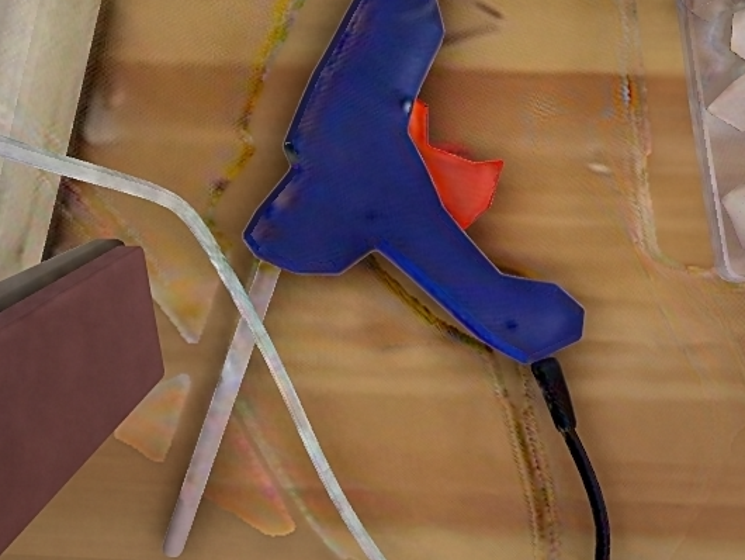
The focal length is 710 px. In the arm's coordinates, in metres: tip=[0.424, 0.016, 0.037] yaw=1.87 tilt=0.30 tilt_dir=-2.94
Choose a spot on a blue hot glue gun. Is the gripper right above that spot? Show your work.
Blue hot glue gun: pixel (342, 203)
Spot straight below the gripper: (443, 282)
Gap right in the picture: about -0.031 m
Gap up in the picture: about 0.024 m
Picture right, in the arm's axes = (cos(yaw), sin(yaw)) = (cos(1.87), sin(1.87)) = (-0.295, 0.956)
Picture up, in the arm's axes = (-sin(yaw), cos(yaw)) = (-0.956, -0.295)
Move = gap right * picture right + gap up * picture up = -0.031 * (-0.295, 0.956) + 0.024 * (-0.956, -0.295) = (-0.014, -0.037) m
Target = tip + move = (0.424, 0.016) + (-0.014, -0.037) = (0.410, -0.021) m
Length of the move = sqrt((-0.014)^2 + (-0.037)^2) = 0.040 m
Lined up (within 0.02 m)? 0.040 >= 0.02, so no
